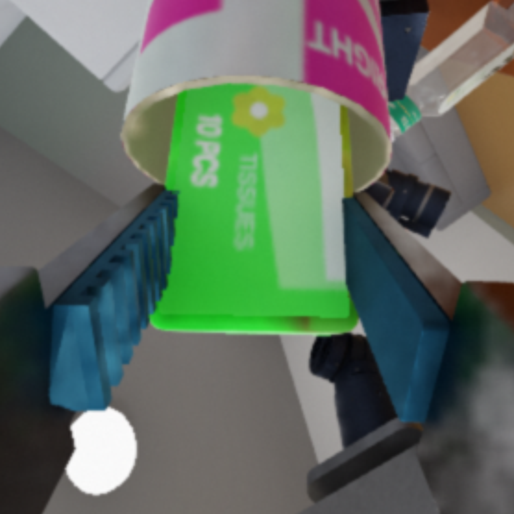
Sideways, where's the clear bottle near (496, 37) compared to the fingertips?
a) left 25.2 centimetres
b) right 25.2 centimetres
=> b
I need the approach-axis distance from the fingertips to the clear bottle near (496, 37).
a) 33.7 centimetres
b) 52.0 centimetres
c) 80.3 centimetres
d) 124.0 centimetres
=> a
